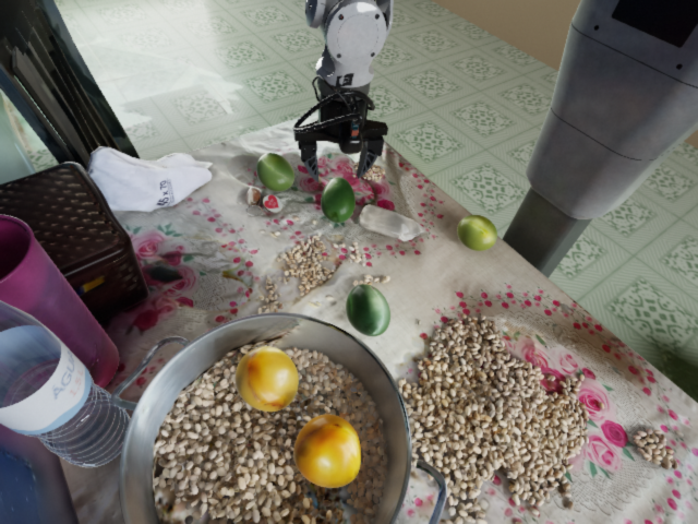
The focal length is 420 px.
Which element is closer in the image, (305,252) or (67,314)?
(67,314)

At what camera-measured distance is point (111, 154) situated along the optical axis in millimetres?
662

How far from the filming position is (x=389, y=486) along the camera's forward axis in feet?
1.461

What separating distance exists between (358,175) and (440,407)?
409 millimetres

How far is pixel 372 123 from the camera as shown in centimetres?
67.3

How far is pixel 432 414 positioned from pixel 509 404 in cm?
10.3

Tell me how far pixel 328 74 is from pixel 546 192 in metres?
0.402

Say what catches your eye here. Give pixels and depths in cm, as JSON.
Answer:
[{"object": "dark brown basket", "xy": [97, 297], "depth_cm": 57.8}, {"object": "yellow oval fruit", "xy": [272, 377], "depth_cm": 46.0}, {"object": "metal pot", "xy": [136, 479], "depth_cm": 41.4}]

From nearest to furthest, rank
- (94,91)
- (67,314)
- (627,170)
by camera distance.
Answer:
(67,314) → (627,170) → (94,91)

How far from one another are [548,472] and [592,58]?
20.80 inches

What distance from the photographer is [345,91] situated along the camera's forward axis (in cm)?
56.6

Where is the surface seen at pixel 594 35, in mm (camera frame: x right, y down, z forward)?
(307, -283, 525)

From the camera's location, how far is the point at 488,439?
52.2 cm

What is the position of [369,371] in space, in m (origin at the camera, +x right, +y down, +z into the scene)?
(0.024, 0.132, 0.507)

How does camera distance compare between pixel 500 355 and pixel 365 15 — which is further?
pixel 500 355

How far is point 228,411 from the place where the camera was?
0.498m

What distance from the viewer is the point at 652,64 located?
0.489 m

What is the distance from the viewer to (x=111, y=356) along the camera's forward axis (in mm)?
553
